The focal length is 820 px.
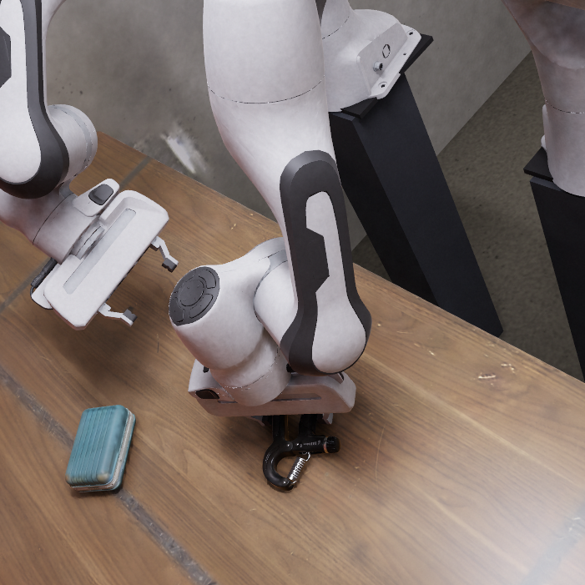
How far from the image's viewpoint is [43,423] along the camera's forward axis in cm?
127.5

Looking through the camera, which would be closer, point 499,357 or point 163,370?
point 499,357

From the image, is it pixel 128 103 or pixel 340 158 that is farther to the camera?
pixel 128 103

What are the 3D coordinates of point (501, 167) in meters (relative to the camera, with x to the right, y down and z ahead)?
(0.609, -0.365, 2.391)

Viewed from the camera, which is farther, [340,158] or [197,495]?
[340,158]

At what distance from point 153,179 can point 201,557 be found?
2.515ft

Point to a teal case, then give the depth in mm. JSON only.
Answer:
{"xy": [110, 431], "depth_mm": 1143}

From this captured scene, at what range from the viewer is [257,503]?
1.04 metres

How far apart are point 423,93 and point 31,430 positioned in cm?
156.4

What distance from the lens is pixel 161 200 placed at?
1.49 meters

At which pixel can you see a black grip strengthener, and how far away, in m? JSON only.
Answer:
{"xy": [305, 437], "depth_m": 1.042}

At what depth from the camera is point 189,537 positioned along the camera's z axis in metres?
1.05

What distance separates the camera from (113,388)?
125.9 cm

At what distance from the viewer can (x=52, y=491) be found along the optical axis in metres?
1.19

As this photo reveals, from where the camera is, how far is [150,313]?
4.346ft

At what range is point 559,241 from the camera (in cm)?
124.6

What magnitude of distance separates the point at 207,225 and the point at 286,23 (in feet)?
2.41

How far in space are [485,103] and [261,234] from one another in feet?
4.89

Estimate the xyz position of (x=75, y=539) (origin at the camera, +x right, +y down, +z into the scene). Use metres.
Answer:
(-0.300, 0.341, 1.119)
